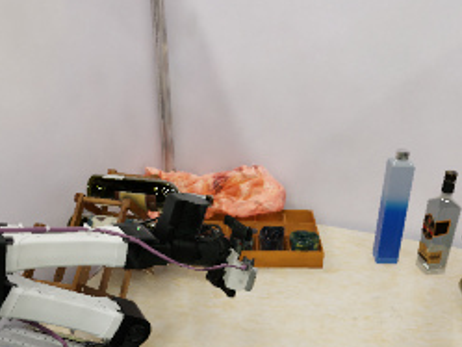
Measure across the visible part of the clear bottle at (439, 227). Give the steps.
Real size ≈ 25.0 cm
Opposite edges: (430, 274), (449, 182)
Apparent size = √((449 - 430)² + (274 - 182)²) = 94 px
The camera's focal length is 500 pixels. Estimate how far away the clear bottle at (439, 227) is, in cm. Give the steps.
Distance = focal length · real size / apparent size = 500 · 25.0 / 94 = 133.0 cm
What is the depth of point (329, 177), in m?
1.50
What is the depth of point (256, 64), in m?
1.41
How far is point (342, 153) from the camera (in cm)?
145.3
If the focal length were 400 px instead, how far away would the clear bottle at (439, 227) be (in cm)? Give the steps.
Distance = focal length · real size / apparent size = 400 · 25.0 / 94 = 106.4 cm
